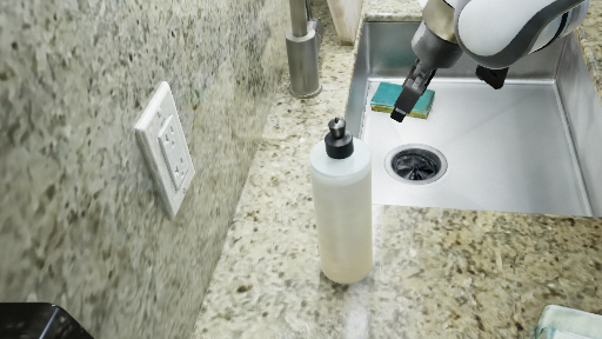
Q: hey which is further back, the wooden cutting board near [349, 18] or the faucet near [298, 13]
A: the wooden cutting board
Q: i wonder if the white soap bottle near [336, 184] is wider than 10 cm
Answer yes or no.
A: no
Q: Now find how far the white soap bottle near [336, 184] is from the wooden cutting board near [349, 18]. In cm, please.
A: 57.3 cm
